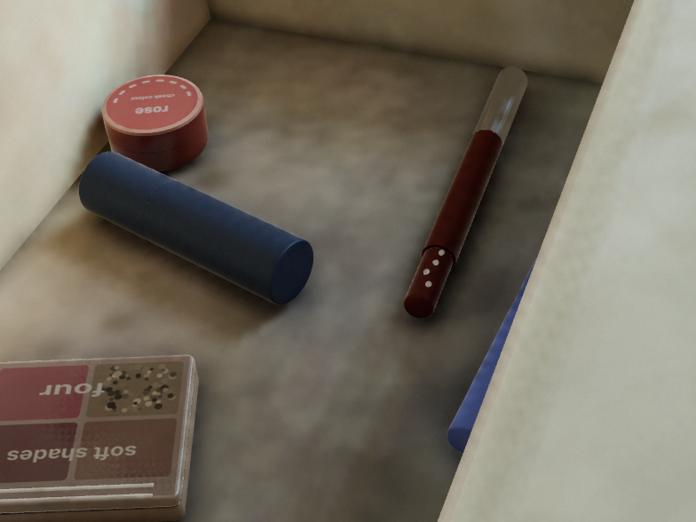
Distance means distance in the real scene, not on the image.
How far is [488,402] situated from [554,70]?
30.1 centimetres

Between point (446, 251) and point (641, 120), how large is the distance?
0.156 meters

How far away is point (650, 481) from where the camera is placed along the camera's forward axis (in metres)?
0.155

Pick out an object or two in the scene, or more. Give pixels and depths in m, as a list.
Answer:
- eyeshadow palette (24, 446): 0.316 m
- navy blue tube (114, 190): 0.383 m
- dark red cosmetic pen (490, 146): 0.405 m
- round red blush jar (197, 144): 0.422 m

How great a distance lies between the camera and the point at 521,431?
0.163 m

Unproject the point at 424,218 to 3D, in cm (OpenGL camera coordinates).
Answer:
(2.6, 1.4, -39.5)

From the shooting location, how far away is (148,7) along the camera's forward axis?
45.1 cm

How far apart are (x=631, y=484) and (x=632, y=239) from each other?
0.050 metres

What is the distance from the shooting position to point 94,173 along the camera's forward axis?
15.29 inches

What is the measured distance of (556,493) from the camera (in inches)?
6.08

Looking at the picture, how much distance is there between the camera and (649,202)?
19.8cm

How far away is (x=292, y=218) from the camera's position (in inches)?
15.69

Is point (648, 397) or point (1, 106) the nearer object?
point (648, 397)

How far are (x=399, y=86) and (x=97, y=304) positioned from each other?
0.154 metres

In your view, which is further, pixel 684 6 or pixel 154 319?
pixel 154 319

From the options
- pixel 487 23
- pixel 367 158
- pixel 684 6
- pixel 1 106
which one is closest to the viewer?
pixel 684 6

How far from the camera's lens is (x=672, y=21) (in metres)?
0.239

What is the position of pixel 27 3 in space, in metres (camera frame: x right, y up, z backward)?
(-0.104, 0.083, -0.382)
